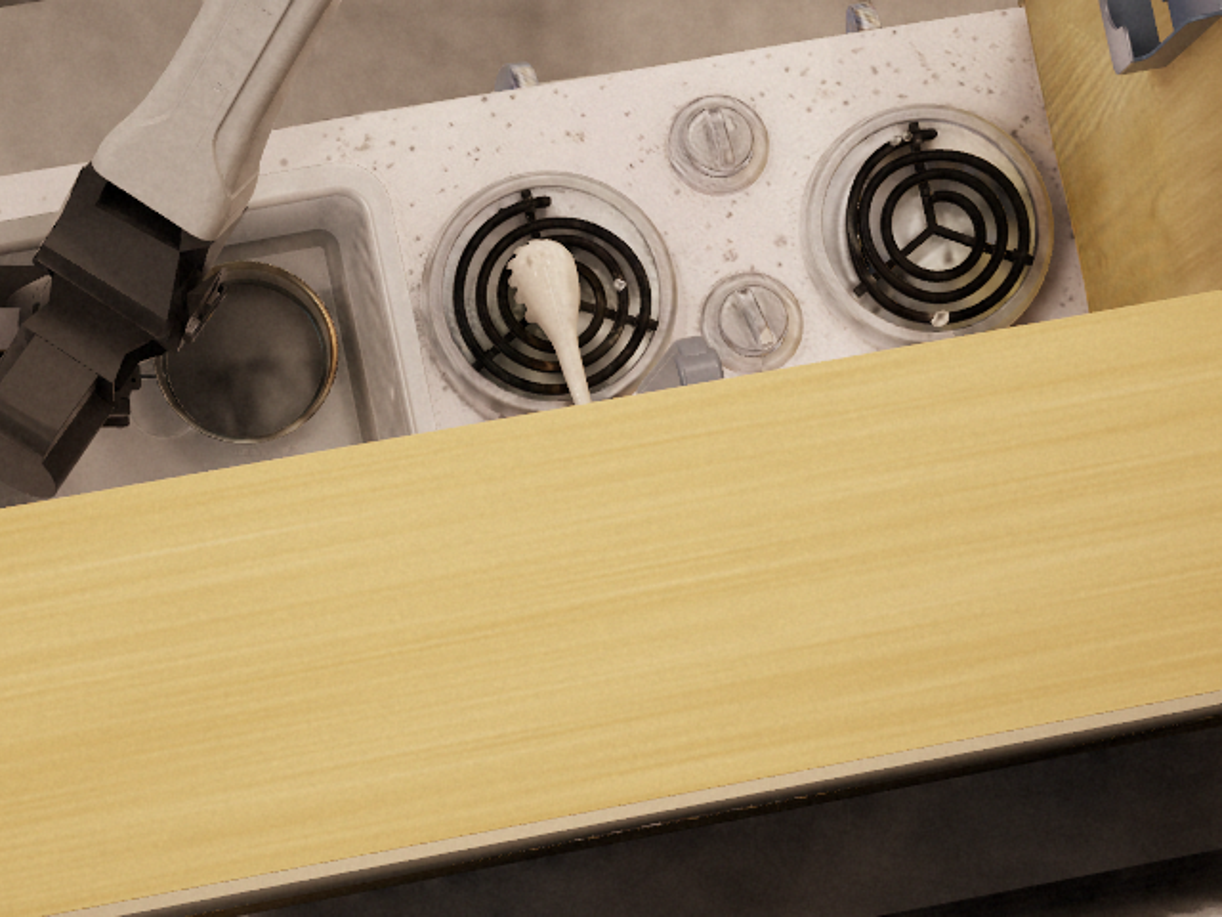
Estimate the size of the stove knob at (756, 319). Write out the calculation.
Actual span: about 3.7 cm
Endpoints: (717, 319), (788, 319)
Apparent span = 788 - 717 = 71 px
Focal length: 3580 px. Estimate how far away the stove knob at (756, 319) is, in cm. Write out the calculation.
Distance from the camera = focal length * actual span / apparent span = 3580 * 3.7 / 71 = 186.6 cm
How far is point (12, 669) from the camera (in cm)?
135.4
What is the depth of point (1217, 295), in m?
1.415
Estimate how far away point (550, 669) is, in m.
1.371
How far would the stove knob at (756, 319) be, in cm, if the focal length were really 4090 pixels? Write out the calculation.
Distance from the camera = focal length * actual span / apparent span = 4090 * 3.7 / 71 = 213.1 cm
